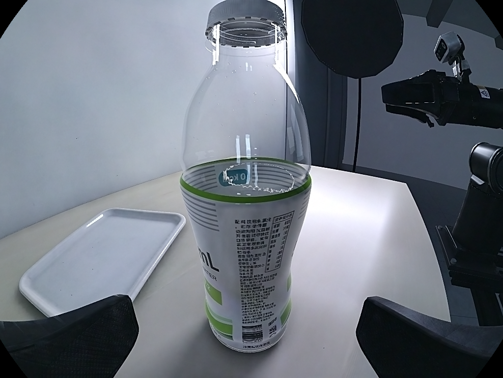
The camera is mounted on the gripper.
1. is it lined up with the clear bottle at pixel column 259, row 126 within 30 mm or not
No.
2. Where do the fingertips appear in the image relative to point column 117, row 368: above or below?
Above.
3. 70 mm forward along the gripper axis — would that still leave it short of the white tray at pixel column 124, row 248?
Yes.
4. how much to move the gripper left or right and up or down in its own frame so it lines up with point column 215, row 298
Left by 20 mm / down by 17 mm.
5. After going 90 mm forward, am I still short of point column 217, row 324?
No.
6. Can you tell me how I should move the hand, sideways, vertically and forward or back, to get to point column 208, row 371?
Left by 31 mm / down by 88 mm / forward by 38 mm.
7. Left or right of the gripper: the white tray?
Left.
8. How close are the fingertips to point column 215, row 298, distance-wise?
54 mm.
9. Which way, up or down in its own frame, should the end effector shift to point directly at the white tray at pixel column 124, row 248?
Down.
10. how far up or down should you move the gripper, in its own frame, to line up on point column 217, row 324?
Down by 45 mm.
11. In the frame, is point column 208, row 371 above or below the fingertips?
Below.
